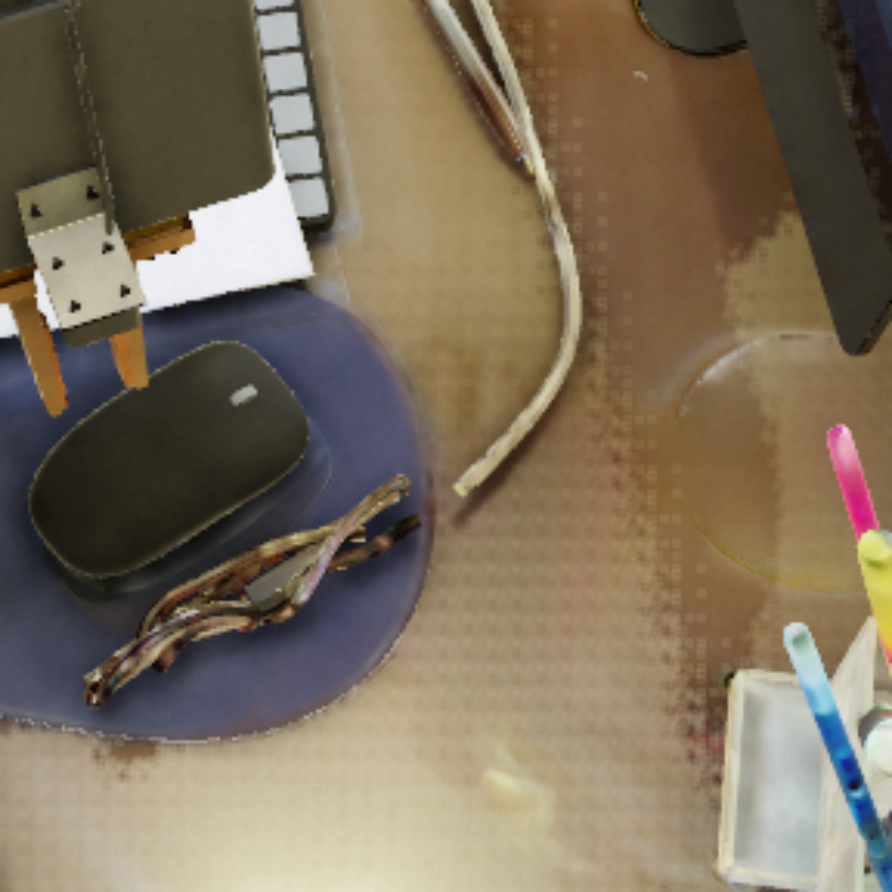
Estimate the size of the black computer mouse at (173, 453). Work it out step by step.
Actual size ≈ 10.9 cm
Opposite edges: (41, 538), (284, 383)
Apparent size = √((284 − 41)² + (538 − 383)²) = 288 px
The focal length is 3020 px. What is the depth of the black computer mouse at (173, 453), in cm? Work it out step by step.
Distance from the camera = focal length × actual size ÷ apparent size = 3020 × 10.9 ÷ 288 = 114.3 cm
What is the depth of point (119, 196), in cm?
92.6
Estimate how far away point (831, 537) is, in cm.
112.0
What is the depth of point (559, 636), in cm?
110.5
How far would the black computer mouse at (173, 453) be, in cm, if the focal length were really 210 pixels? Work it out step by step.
Distance from the camera = focal length × actual size ÷ apparent size = 210 × 10.9 ÷ 288 = 7.9 cm
